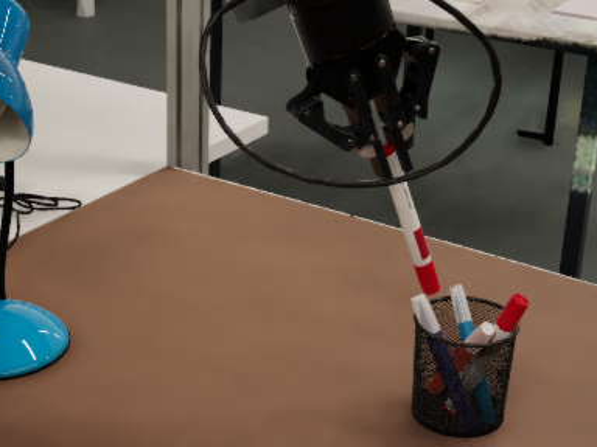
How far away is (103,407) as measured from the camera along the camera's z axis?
1.162 metres

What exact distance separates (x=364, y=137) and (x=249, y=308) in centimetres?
35.7

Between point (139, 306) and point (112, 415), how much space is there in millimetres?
207

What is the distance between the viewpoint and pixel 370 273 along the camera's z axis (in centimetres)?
143.2

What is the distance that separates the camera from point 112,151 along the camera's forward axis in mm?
1772

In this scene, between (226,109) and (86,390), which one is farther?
(226,109)

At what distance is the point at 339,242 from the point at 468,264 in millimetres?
150

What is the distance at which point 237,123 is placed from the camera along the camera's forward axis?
189.4cm

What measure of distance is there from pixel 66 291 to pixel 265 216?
0.295m

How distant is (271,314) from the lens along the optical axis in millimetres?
1337

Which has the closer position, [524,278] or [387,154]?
[387,154]

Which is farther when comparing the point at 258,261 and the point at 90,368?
the point at 258,261

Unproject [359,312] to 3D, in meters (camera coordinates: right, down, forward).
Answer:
(0.063, 0.092, 1.347)

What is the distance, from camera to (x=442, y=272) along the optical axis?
4.733 feet

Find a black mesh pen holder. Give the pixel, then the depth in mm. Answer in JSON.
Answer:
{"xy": [436, 421], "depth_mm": 1140}

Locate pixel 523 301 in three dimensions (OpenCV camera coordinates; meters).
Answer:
(0.187, 0.065, 1.094)

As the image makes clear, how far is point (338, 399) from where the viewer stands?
1190 mm

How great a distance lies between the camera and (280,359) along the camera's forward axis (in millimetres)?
1253
